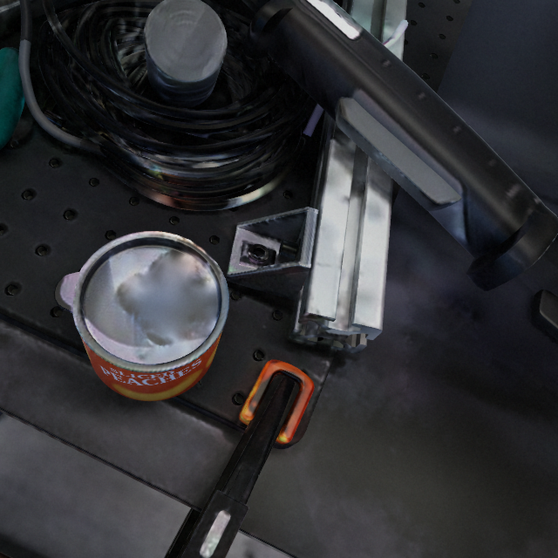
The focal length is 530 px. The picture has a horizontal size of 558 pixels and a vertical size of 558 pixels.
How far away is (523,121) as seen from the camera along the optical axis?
424 mm

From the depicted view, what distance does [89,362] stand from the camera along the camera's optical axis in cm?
27.6

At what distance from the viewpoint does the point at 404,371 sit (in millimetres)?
311

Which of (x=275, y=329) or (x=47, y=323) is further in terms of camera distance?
(x=275, y=329)

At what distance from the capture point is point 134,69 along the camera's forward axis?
346mm

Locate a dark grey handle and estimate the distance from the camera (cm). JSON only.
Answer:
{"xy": [293, 29], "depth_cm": 27.6}

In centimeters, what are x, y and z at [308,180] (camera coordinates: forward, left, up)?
(33.6, -1.8, 6.2)

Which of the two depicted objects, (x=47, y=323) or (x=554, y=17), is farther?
(x=554, y=17)

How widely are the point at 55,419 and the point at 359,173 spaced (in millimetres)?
210

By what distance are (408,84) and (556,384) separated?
7.97 inches

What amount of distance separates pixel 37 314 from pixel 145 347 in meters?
0.08

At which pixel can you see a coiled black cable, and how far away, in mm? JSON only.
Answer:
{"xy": [122, 38], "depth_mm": 332}

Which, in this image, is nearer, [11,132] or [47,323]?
[47,323]

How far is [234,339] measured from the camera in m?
0.28

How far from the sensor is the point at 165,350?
0.729 ft

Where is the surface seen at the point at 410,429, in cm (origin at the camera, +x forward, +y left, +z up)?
(29.7, -7.3, -8.4)

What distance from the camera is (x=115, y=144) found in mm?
295

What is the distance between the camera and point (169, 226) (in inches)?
11.90

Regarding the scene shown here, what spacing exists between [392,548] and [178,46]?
27.8 centimetres
